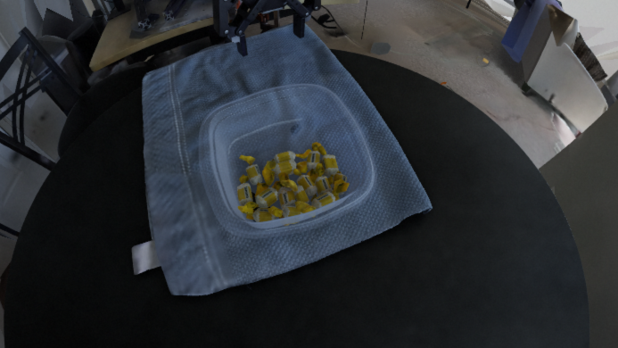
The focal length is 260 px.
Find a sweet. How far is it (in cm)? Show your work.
Location: (291, 164)
Opposite edges: (264, 177), (306, 162)
Span in the image = sqrt((306 - 264)^2 + (177 - 162)^2) = 45 px
True span ≈ 5.3 cm
Distance from the camera = focal length * true span / span in the image = 260 * 5.3 / 45 = 30.6 cm
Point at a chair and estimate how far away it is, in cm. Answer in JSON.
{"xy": [76, 118], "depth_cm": 70.6}
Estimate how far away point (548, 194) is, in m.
0.33
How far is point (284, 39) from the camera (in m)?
0.42
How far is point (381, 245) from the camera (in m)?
0.29
